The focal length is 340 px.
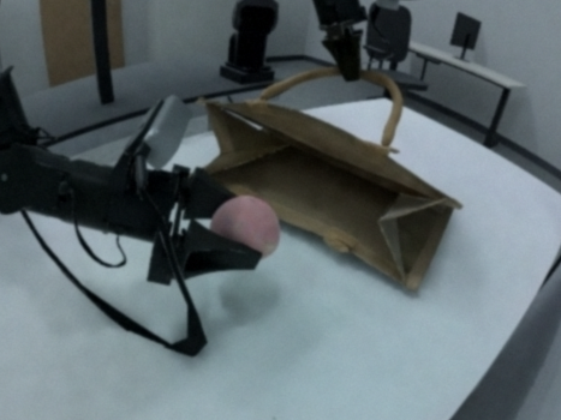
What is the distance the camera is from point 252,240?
0.932ft

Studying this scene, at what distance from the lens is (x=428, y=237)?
1.473 ft

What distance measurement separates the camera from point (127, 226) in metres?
0.252

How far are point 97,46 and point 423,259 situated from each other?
2.283 feet

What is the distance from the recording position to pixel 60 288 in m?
0.339

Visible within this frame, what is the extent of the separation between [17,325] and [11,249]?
15.4cm

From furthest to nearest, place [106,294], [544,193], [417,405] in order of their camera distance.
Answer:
[544,193] > [106,294] > [417,405]

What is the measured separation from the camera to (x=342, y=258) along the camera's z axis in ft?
1.344

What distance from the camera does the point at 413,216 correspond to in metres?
0.472

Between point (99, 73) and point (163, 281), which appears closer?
point (163, 281)

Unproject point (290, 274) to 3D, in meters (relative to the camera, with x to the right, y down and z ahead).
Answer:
(0.011, 0.074, 0.383)

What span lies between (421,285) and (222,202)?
0.835 ft

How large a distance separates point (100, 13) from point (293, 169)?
498 mm

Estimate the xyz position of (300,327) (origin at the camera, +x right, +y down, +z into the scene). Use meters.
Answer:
(0.020, 0.118, 0.325)

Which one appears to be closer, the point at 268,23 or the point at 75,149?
the point at 75,149

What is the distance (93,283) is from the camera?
350 millimetres

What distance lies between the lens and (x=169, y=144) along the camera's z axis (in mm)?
221
